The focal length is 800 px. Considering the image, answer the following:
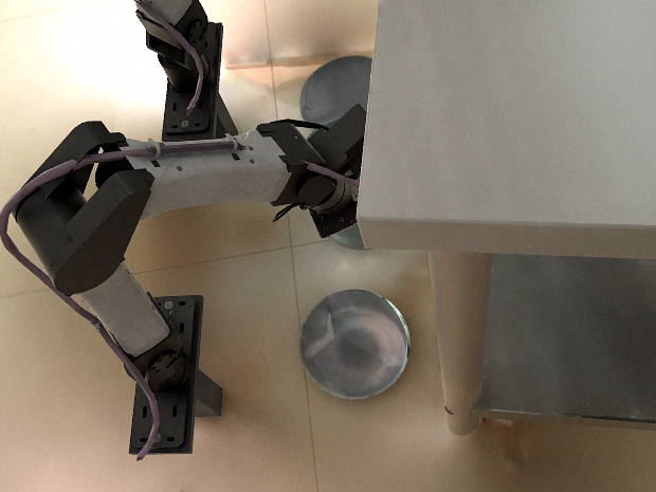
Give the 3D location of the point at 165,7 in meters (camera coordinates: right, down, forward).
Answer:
(-0.216, -0.316, 1.062)

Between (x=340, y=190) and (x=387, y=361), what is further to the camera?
(x=387, y=361)

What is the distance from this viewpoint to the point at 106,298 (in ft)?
2.59

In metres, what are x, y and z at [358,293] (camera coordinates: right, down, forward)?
(0.046, 0.073, 1.220)

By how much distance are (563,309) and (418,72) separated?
629 mm

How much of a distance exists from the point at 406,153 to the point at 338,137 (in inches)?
17.90

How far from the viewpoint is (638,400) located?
94.4cm

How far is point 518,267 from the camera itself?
3.388 feet

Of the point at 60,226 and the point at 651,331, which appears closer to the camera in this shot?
the point at 60,226

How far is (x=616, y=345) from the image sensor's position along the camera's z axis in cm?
97.3

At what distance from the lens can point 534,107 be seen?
1.406ft

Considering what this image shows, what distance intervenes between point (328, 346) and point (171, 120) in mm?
417

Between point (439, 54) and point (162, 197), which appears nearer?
point (439, 54)

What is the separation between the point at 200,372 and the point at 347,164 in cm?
40.9

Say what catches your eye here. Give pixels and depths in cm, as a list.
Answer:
- shallow silver-grey dish [363,340]: 122.5 cm

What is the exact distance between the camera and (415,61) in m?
0.45

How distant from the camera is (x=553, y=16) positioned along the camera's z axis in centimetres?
45.0

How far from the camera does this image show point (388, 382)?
3.848ft
